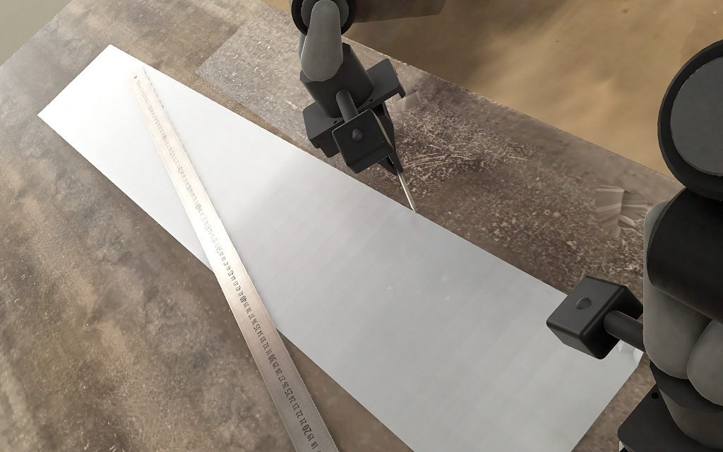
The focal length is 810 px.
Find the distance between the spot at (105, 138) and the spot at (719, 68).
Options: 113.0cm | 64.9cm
113.0cm
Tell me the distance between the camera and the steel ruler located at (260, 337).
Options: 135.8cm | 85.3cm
85.3cm
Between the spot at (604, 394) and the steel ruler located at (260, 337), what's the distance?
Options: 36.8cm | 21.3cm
36.8cm
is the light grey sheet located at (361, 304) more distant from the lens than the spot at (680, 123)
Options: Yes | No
Yes
